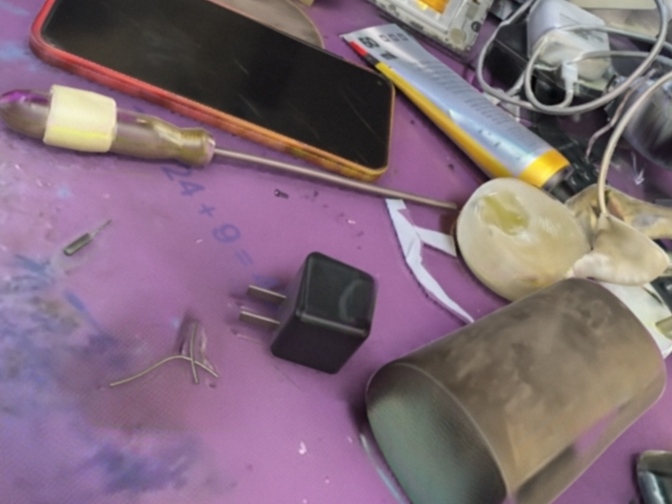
Depth estimate for the black plug adapter at 314,330, please. Answer in inches. A rough figure will do. Spell it out. -> Eleven inches
Determine whether the black smartphone at 294,82 is positioned at a distance of less than 10 inches from the camera. Answer yes or no. -> No
Answer this for the image: the point at 22,212 closer to the camera than the point at 81,434? Answer yes or no. -> No
Determine whether the point at 525,223 is positioned farther from the camera than the point at 444,479. Answer yes or no. -> Yes
What is the direct line distance between the point at 194,472 and the brown cylinder at 464,443? Answer in inches. A rough figure will do. Spell it out. -> Three inches
